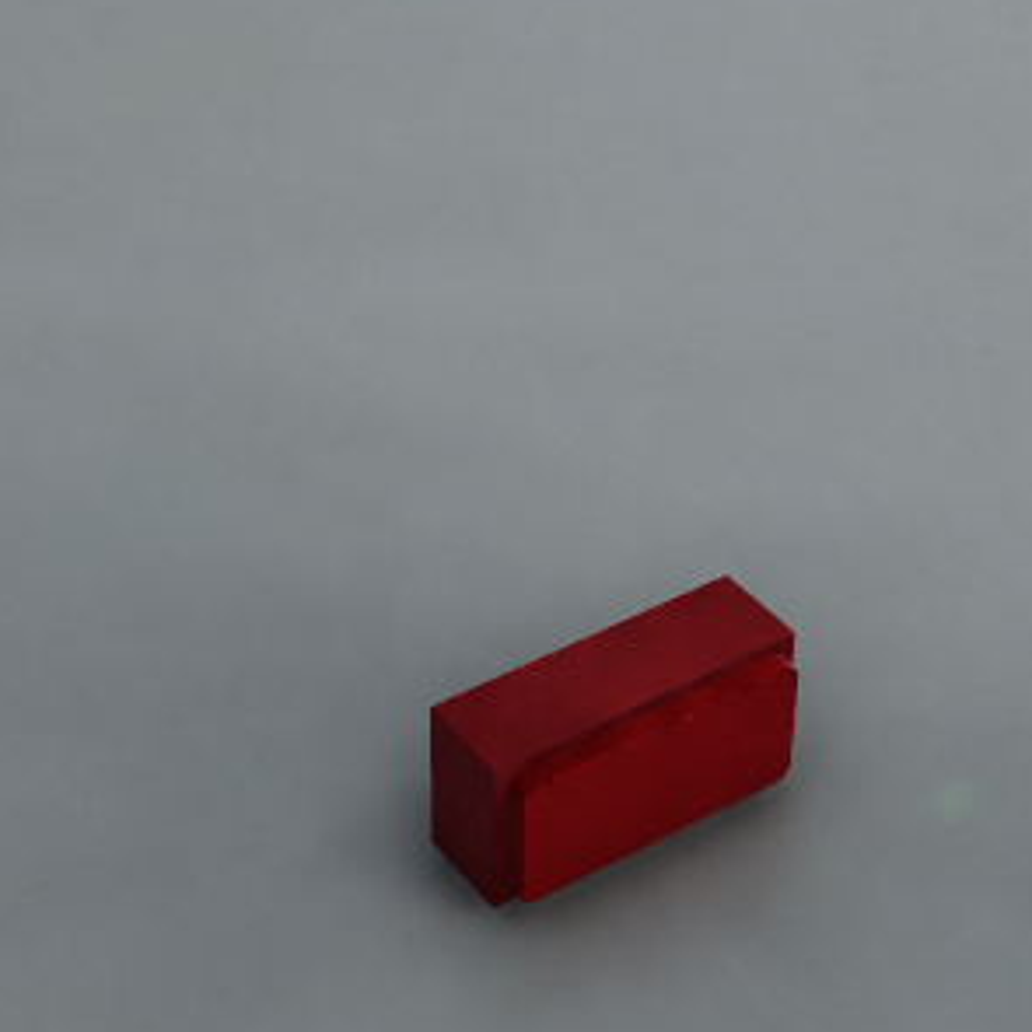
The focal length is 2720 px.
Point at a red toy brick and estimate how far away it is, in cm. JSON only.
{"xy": [529, 767], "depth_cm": 44.7}
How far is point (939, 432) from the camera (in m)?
0.576
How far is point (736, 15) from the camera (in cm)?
74.3
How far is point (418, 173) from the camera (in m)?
0.674
